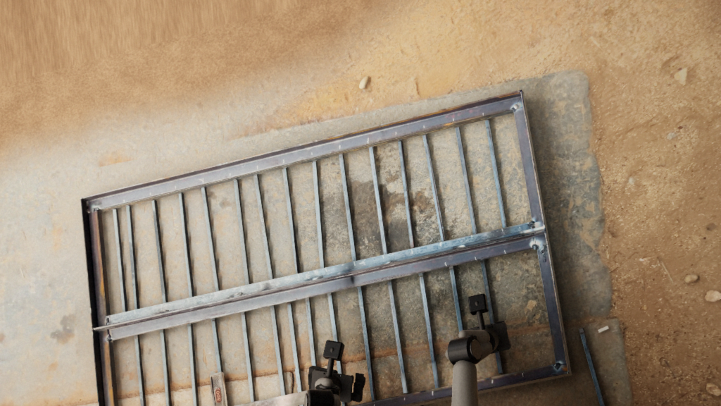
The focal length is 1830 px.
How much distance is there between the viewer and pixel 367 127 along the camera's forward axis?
4.622 metres

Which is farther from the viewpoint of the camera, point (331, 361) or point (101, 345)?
point (101, 345)

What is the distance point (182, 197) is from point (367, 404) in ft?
2.536

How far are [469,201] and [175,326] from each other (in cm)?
82.8

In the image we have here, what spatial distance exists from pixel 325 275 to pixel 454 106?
0.532m

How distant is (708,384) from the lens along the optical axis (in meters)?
4.241

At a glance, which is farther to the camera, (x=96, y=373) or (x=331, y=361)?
(x=96, y=373)

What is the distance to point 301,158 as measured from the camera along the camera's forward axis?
4.691 metres

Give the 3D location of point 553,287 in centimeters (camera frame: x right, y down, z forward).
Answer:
(46.2, 20.1, 436.6)

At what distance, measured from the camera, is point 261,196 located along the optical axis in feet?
15.522

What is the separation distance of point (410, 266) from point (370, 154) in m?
0.324

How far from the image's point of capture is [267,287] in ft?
15.203

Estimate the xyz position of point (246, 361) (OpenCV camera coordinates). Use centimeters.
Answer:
(-28.7, 40.1, 462.1)

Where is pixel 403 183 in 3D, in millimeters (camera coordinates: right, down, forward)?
(107, -49, 4603)

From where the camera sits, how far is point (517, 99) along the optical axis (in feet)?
14.895

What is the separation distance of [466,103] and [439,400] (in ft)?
2.433

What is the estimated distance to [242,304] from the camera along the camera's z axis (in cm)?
464.5

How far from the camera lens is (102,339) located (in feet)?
15.581

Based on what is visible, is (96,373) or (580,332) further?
(96,373)

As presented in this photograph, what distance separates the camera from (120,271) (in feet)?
15.749

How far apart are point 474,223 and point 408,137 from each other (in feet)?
0.965
